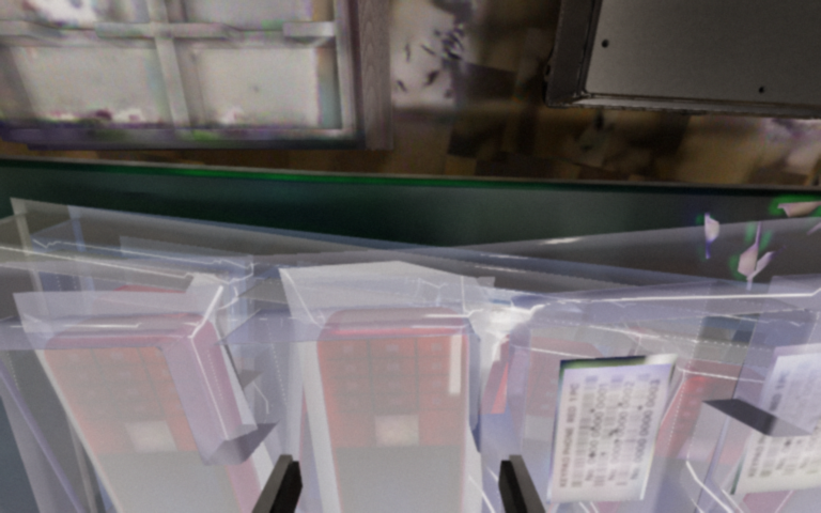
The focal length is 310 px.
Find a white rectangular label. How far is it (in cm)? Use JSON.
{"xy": [610, 435], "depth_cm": 12.0}
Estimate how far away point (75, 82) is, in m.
0.29
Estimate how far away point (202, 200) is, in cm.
15.3
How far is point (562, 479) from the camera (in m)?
0.13
